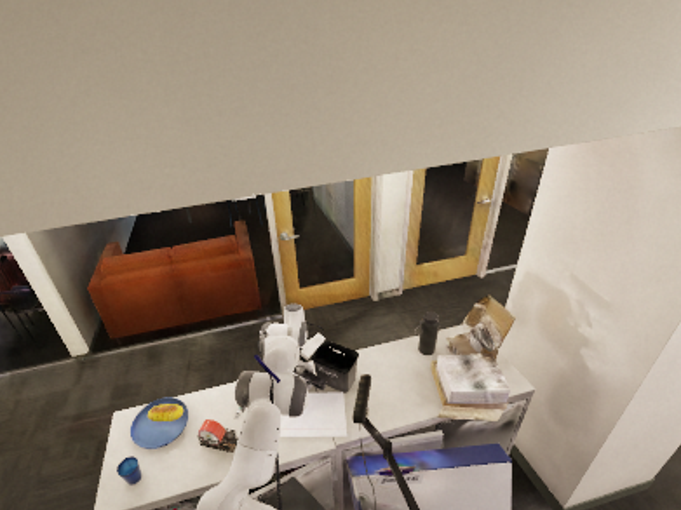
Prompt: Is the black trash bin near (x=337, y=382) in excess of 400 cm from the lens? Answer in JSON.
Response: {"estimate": false}

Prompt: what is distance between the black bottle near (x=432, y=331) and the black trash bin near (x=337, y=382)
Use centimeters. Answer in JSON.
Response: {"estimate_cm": 51}

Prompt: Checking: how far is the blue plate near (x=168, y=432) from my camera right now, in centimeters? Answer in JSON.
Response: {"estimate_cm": 151}

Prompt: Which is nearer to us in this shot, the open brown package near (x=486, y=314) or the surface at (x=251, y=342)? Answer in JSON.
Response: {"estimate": "open brown package near (x=486, y=314)"}

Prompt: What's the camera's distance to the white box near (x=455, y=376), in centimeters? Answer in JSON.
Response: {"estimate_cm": 163}

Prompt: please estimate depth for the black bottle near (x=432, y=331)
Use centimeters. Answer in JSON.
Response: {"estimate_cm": 181}

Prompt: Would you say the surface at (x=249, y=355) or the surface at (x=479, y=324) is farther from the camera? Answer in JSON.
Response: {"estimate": "surface at (x=249, y=355)"}

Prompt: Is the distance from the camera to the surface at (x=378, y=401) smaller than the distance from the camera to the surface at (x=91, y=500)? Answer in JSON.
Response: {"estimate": true}

